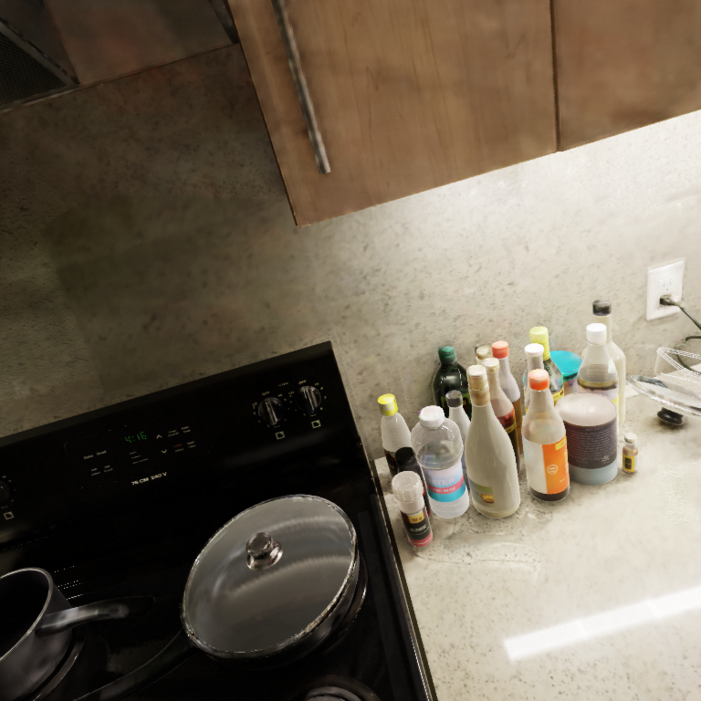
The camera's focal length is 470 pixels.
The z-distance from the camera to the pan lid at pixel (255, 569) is 26.7 inches.
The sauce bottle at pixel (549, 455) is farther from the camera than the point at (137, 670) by 7.2 inches.
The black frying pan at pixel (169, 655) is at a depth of 24.3 inches.
